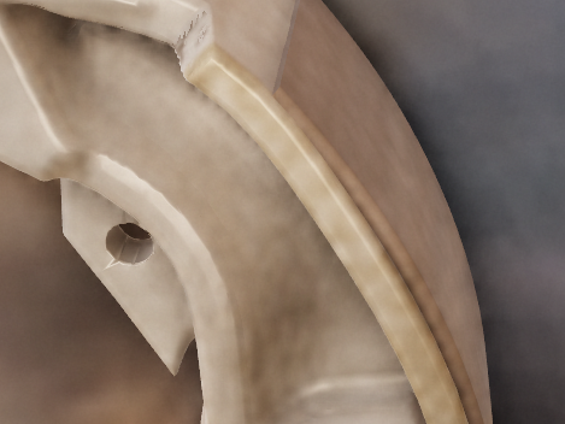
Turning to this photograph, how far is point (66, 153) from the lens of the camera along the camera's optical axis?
76mm

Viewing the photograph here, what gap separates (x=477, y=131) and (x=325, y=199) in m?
0.03

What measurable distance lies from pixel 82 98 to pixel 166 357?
0.03m

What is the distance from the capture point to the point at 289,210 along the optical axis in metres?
0.08

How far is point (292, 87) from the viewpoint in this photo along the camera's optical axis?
7.0 cm

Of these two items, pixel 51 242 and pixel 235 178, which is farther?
pixel 51 242

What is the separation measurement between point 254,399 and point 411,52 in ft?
0.11

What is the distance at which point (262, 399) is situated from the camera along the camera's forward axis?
8.9cm

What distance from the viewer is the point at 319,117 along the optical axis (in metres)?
0.07

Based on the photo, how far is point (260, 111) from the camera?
0.224 ft

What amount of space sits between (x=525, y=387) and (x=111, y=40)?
58 mm

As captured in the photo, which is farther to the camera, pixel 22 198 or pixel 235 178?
pixel 22 198

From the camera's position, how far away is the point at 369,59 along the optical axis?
93 millimetres

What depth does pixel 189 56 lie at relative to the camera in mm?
69

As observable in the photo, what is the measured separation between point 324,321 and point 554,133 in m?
0.03

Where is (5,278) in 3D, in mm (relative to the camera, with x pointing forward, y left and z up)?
(108, 28, -7)

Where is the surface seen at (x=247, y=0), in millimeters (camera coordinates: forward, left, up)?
(77, 3, 15)

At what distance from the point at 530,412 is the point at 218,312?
0.145ft

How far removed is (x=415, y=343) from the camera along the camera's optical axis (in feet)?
0.25

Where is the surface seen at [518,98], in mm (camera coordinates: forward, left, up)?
(94, -21, 10)
